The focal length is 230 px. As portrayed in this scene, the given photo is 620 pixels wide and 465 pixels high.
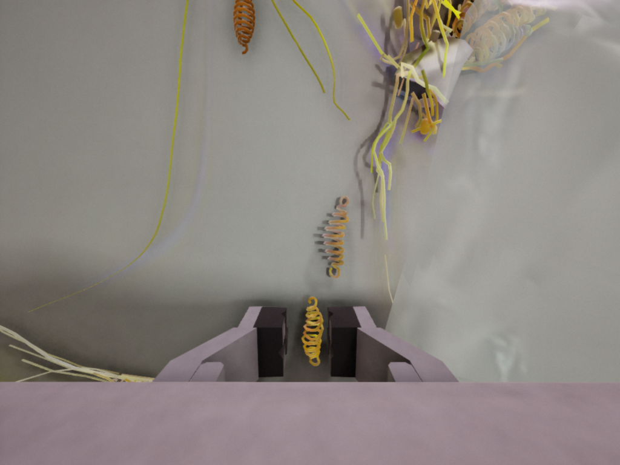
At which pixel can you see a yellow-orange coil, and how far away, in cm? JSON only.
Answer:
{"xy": [319, 336], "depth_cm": 9.3}

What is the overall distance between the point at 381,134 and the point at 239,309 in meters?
0.09

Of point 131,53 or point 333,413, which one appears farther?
point 131,53

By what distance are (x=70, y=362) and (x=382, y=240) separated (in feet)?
0.48

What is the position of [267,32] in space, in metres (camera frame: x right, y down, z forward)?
(-0.016, -0.073, 0.083)

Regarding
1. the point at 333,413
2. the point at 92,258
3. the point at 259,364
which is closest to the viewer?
the point at 333,413

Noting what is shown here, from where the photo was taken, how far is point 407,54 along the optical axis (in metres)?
0.08

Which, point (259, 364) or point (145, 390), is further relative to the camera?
point (259, 364)

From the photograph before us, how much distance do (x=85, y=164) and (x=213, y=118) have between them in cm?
5.5

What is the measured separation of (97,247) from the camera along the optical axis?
0.10 meters

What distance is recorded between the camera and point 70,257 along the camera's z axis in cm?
9.5

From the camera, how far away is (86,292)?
9.7 cm

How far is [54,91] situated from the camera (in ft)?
0.28

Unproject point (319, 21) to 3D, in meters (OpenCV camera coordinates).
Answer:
(0.004, -0.077, 0.082)

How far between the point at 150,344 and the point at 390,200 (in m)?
0.12

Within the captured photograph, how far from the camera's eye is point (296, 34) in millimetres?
83

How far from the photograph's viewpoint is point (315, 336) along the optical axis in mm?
98

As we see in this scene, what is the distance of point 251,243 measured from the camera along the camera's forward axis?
0.308 ft
